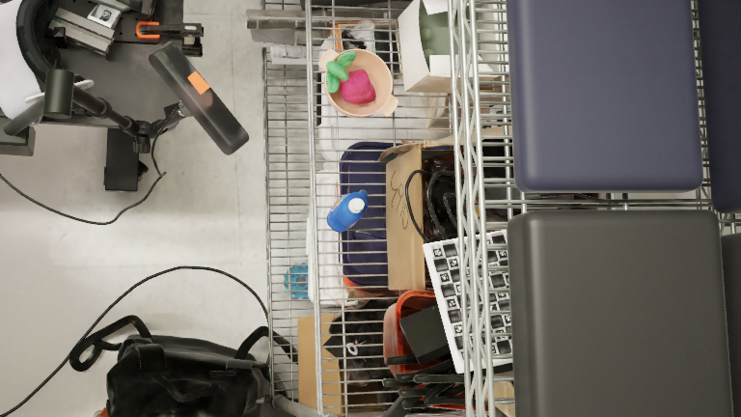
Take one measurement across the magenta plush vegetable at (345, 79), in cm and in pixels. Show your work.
Actual span ≈ 8.8 cm
Edges: (336, 61), (358, 105)
Apparent span = √((358 − 336)² + (105 − 61)²) = 49 px
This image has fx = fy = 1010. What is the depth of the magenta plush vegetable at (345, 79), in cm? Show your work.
Distance from the camera = focal length × actual span ÷ apparent span = 1010 × 8.8 ÷ 49 = 181.4 cm
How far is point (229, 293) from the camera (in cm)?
243.5
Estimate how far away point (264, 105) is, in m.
2.388
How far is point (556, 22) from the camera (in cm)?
92.2
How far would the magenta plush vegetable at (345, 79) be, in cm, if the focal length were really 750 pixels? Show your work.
Distance from the camera = focal length × actual span ÷ apparent span = 750 × 8.8 ÷ 49 = 134.7 cm
